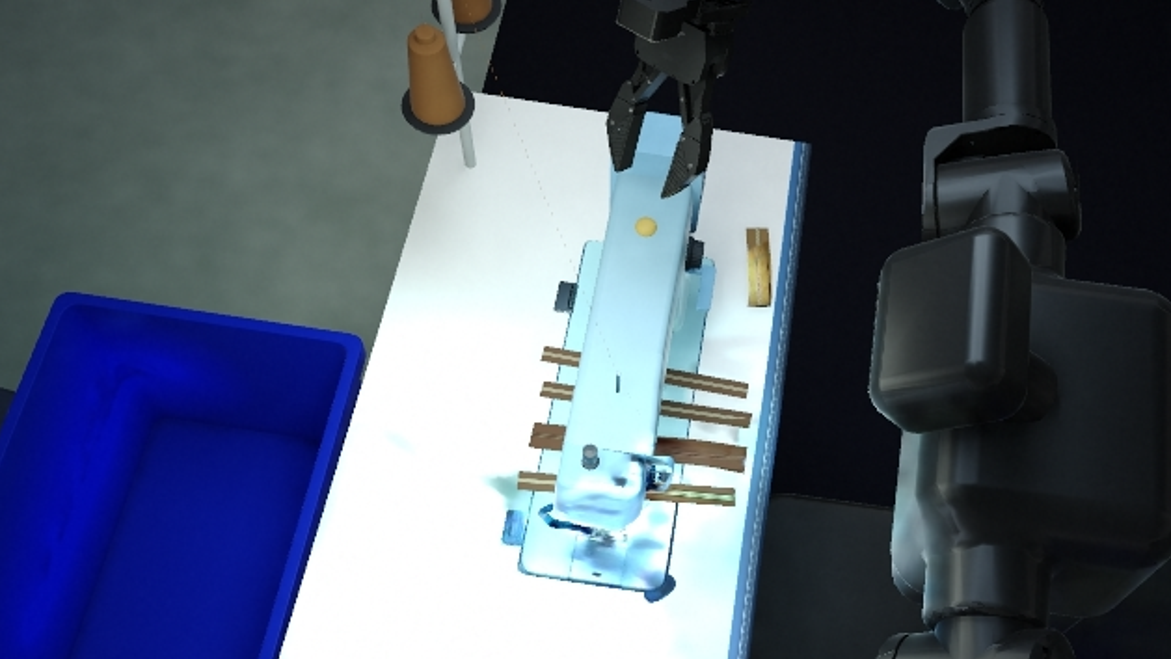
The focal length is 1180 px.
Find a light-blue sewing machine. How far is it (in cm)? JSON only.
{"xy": [609, 324], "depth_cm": 130.3}
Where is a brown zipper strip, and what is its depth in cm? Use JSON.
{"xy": [710, 458], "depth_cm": 147.3}
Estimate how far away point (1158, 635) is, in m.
1.26
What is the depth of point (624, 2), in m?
1.04
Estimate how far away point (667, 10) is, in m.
1.03
